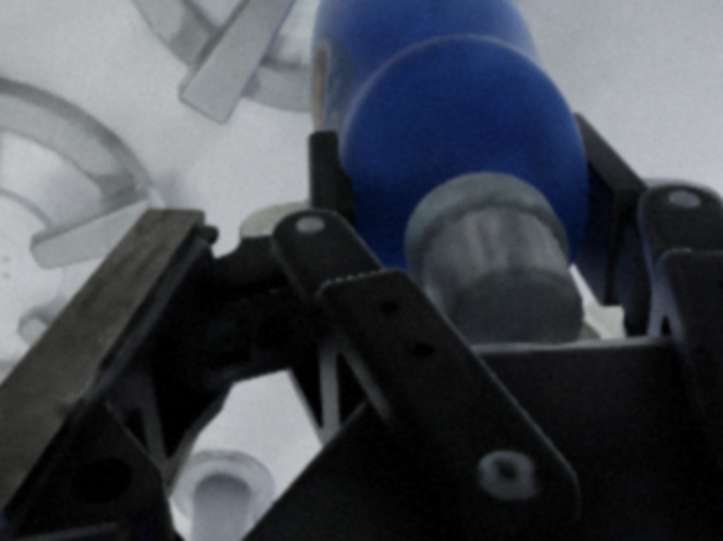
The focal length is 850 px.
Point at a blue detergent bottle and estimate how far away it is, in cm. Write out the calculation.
Pixel: (463, 77)
Edges: (338, 158), (545, 71)
Apparent span = sqrt((545 - 338)^2 + (158 - 71)^2) = 225 px
Actual span ≈ 3.8 cm
Distance from the camera = focal length * actual span / apparent span = 850 * 3.8 / 225 = 14.4 cm
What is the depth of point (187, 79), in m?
0.259
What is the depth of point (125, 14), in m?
0.273
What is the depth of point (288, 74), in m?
0.270
